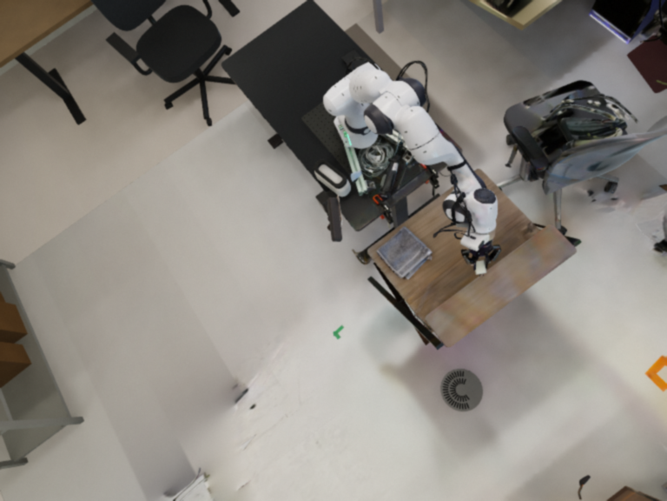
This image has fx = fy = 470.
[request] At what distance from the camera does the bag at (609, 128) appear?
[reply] The photo places the bag at (609, 128) at a depth of 1.96 metres.
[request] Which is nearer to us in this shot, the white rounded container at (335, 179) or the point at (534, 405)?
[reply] Of the white rounded container at (335, 179) and the point at (534, 405), the lower depth value goes to the white rounded container at (335, 179).
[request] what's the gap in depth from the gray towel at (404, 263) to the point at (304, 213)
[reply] The extra depth of the point at (304, 213) over the gray towel at (404, 263) is 0.95 metres.
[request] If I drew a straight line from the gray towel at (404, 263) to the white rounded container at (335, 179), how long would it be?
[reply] The Euclidean distance from the gray towel at (404, 263) to the white rounded container at (335, 179) measures 0.47 metres.
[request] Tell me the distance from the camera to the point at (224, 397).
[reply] The depth of the point at (224, 397) is 2.67 metres.
